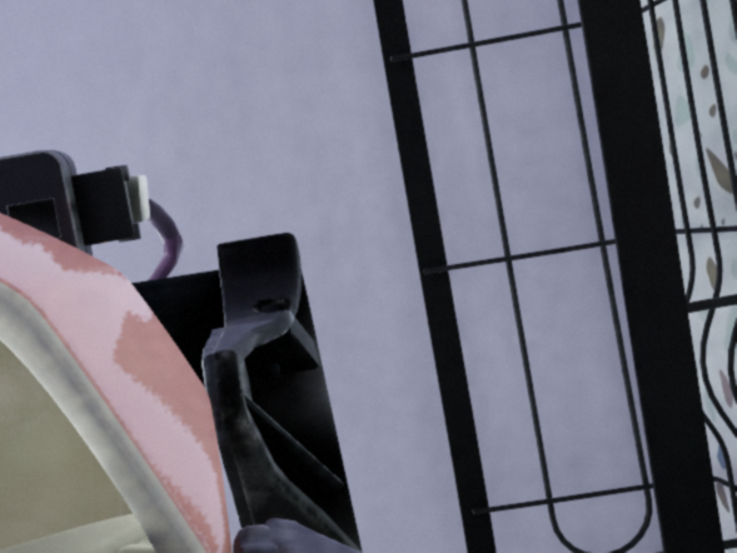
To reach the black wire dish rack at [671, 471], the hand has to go right.
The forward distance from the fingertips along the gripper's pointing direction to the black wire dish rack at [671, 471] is 13.1 cm.
